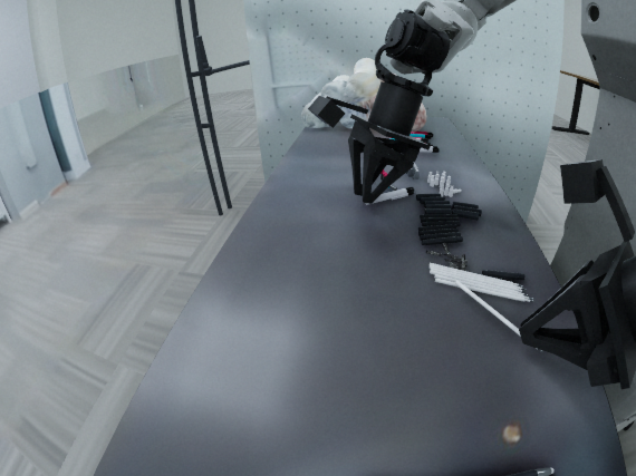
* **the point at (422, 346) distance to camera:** 0.236 meters
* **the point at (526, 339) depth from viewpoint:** 0.203 meters
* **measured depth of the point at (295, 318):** 0.270 meters
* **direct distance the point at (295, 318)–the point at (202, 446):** 0.137 meters
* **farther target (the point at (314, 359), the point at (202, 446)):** The point at (314, 359)
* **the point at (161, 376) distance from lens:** 0.219 meters
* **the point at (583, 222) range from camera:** 0.395 meters
